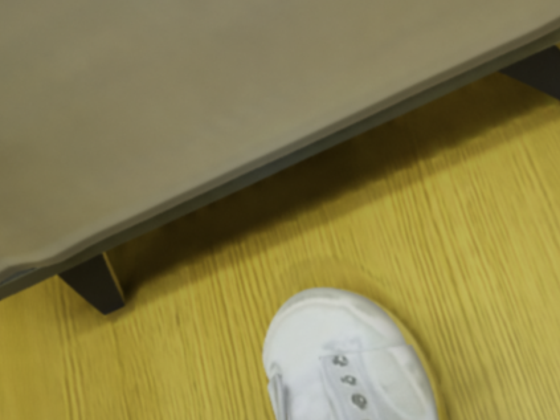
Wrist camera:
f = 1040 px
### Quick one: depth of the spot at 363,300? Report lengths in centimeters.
63.4cm

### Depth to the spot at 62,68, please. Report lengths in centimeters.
45.9cm

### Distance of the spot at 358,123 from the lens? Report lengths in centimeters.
56.0cm

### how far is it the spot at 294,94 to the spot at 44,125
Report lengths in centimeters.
12.0cm

